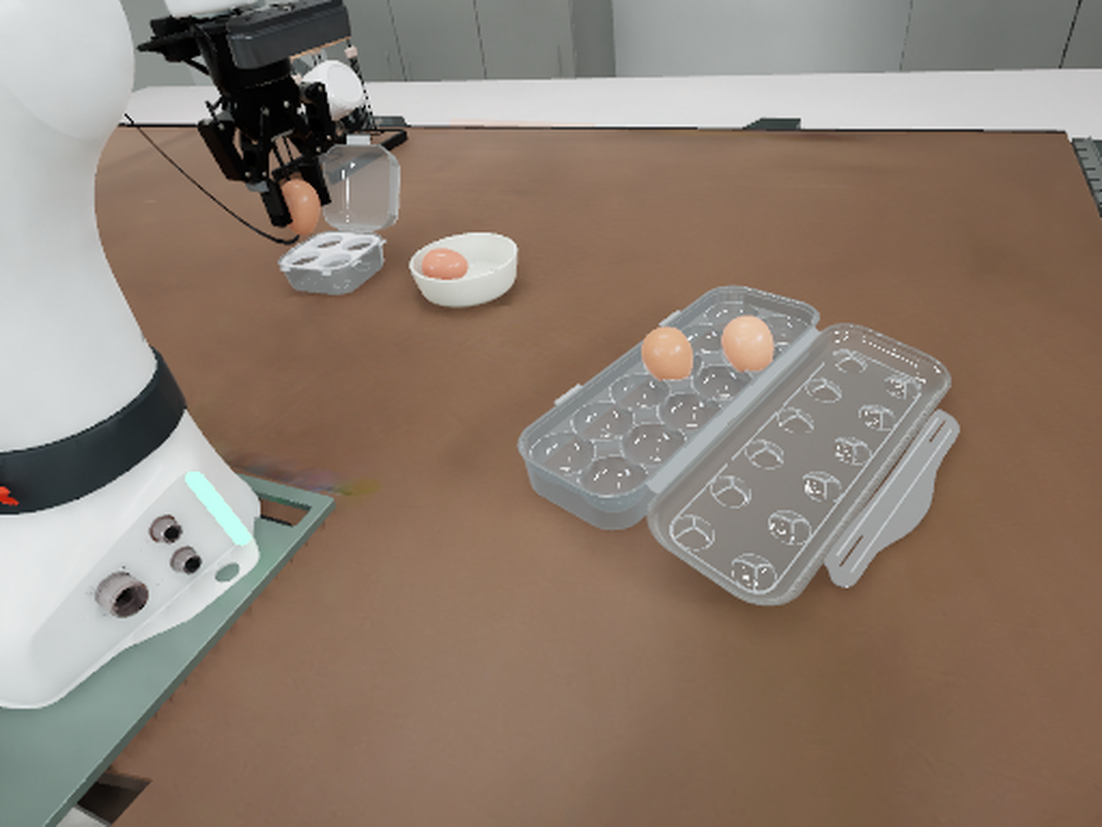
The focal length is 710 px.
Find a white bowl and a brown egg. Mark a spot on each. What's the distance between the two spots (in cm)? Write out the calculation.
White bowl: pixel (485, 250), depth ~ 82.8 cm
Brown egg: pixel (306, 194), depth ~ 73.3 cm
Difference in the image plane ~ 18.1 cm
Depth difference = 82.8 - 73.3 = 9.5 cm
Straight-line distance = sqrt(difference in the image plane**2 + depth difference**2) = sqrt(18.1**2 + 9.5**2) = 20.4 cm
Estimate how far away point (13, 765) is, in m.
0.385
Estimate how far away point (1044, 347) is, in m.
0.594
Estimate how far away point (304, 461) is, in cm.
58.2
